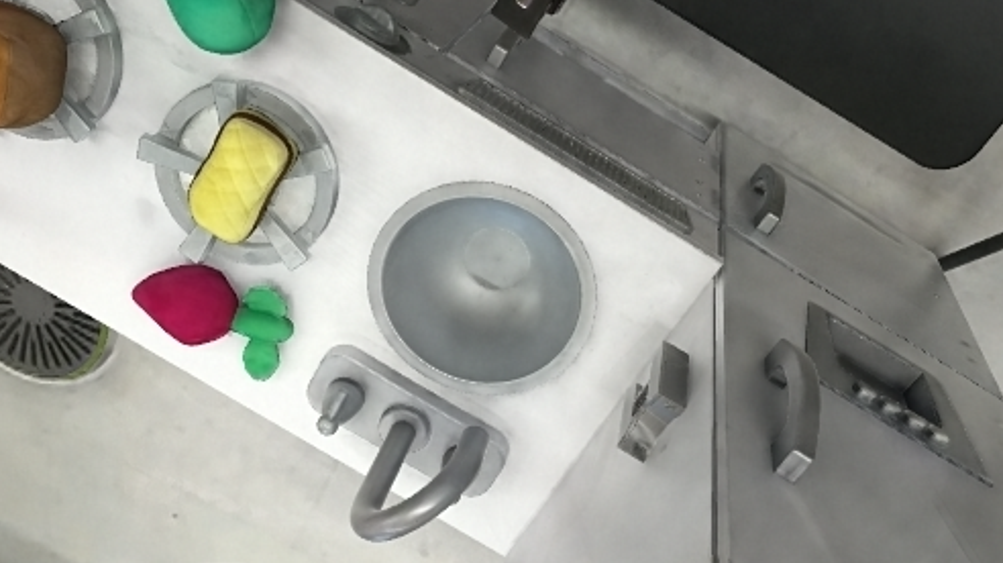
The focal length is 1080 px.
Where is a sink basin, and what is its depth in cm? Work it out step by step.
Position in the image: (478, 302)
Edge pixels: (366, 288), (597, 288)
Apparent span = 597 - 366 = 231 px
Real span ≈ 16.5 cm
Distance from the camera = focal length × real span / apparent span = 1080 × 16.5 / 231 = 77.1 cm
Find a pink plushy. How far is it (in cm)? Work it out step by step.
Position in the image: (184, 317)
Edge pixels: (146, 277), (280, 342)
Apparent span = √((280 - 146)² + (342 - 277)²) = 149 px
Real span ≈ 10.5 cm
Distance from the camera = focal length × real span / apparent span = 1080 × 10.5 / 149 = 76.1 cm
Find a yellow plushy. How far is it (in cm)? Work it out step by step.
Position in the image: (247, 139)
Edge pixels: (208, 230), (272, 120)
Apparent span = √((272 - 208)² + (230 - 120)²) = 127 px
Real span ≈ 8.5 cm
Distance from the camera = focal length × real span / apparent span = 1080 × 8.5 / 127 = 72.3 cm
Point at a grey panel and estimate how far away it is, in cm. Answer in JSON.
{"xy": [802, 217], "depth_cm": 93.7}
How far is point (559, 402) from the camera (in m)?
0.790
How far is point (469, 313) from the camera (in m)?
0.827
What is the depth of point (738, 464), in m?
0.518
